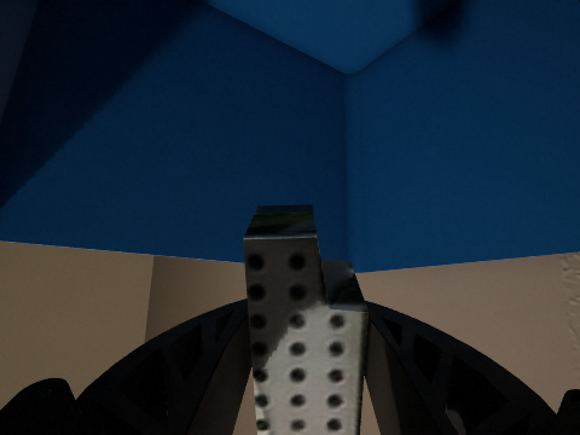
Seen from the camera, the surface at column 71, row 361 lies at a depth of one hundred twenty-five centimetres.
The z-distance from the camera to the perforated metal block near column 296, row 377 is ten centimetres.
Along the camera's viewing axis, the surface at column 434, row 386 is seven centimetres out.
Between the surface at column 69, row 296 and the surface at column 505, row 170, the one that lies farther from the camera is the surface at column 69, row 296.
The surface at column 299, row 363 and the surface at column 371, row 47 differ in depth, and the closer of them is the surface at column 299, row 363.
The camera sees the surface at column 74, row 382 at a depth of one hundred twenty-four centimetres.
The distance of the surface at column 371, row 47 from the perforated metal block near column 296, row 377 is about forty-two centimetres.
